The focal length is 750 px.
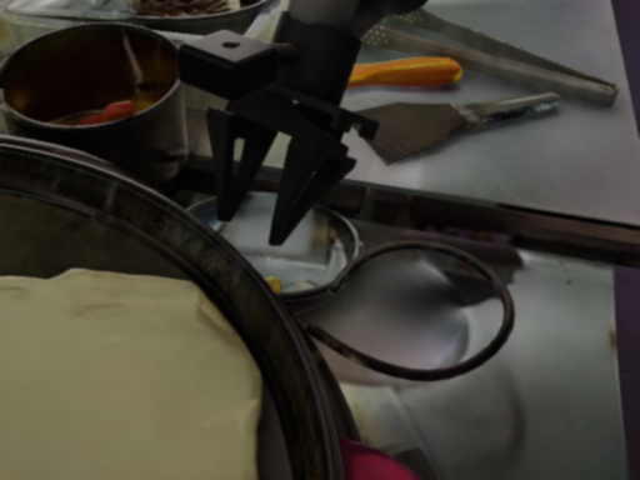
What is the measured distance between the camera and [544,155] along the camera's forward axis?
27.37 inches

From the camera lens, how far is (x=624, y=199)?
2.114 feet

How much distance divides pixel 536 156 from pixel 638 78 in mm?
1316

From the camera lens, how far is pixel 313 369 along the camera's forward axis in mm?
384

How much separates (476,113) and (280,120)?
1.024 ft

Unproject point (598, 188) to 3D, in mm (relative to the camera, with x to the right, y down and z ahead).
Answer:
(242, -45, 656)

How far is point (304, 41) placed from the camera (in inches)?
18.54

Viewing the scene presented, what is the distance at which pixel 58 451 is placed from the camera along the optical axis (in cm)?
36.3

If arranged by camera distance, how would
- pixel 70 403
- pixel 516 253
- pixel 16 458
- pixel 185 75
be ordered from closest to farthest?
pixel 16 458 < pixel 70 403 < pixel 185 75 < pixel 516 253

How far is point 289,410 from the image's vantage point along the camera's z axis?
396mm

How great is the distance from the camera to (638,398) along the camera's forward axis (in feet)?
5.017

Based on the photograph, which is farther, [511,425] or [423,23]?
[423,23]

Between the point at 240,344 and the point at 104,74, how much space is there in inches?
13.88

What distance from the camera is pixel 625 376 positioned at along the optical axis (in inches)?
61.97

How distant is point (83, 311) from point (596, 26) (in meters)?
0.785

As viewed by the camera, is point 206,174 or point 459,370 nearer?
point 459,370

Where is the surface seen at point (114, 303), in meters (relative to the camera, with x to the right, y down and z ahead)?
(-0.122, 0.038, 0.448)
